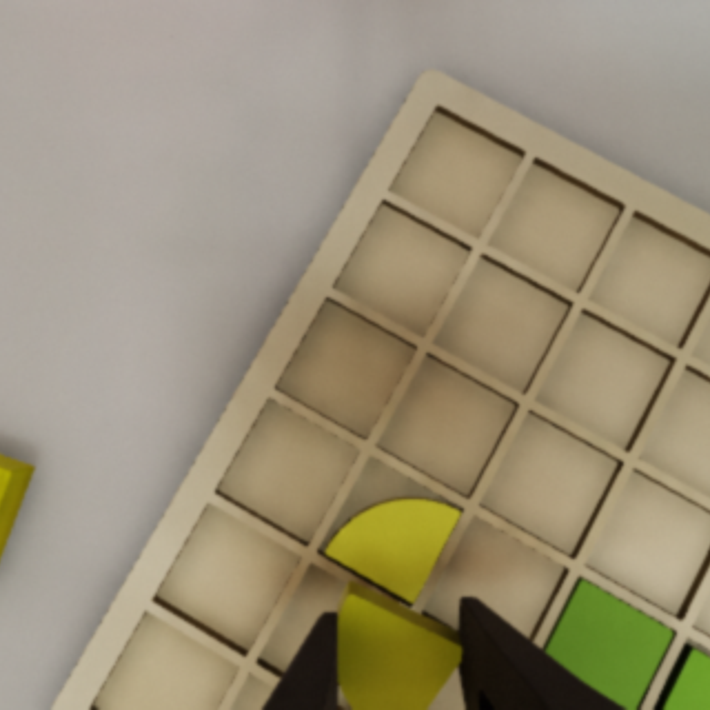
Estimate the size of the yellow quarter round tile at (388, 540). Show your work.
Actual size ≈ 2.2 cm
Edge pixels: (368, 577), (414, 497)
Size in pixels = sqrt((414 - 368)^2 + (577 - 497)^2) = 92 px
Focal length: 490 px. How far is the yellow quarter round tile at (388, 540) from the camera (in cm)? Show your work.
Depth = focal length * actual size / size in pixels = 490 * 2.2 / 92 = 11.7 cm
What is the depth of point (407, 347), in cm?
12.8
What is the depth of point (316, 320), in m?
0.128
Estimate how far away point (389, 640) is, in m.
0.089
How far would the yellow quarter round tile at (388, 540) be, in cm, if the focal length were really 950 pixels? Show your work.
Depth = focal length * actual size / size in pixels = 950 * 2.2 / 92 = 22.7 cm
